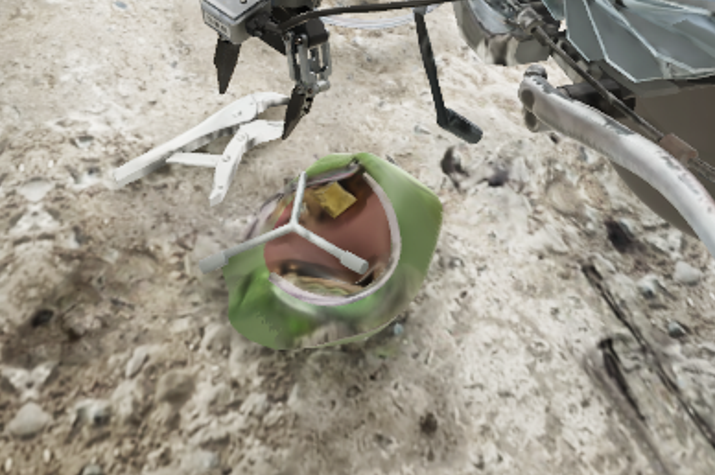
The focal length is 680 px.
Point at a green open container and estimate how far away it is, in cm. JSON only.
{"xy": [389, 232], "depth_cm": 54.5}
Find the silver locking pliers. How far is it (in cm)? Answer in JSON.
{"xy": [220, 122], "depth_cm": 65.4}
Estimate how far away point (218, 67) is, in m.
0.65
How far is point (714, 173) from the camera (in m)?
0.31
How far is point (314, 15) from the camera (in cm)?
49.5
